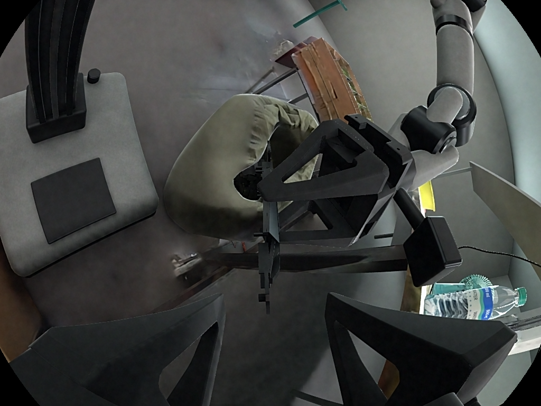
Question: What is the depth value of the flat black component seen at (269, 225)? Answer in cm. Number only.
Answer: 11.5

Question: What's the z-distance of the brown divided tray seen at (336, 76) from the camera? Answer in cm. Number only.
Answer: 68.1

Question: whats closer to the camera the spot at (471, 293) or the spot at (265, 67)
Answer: spot at (471, 293)

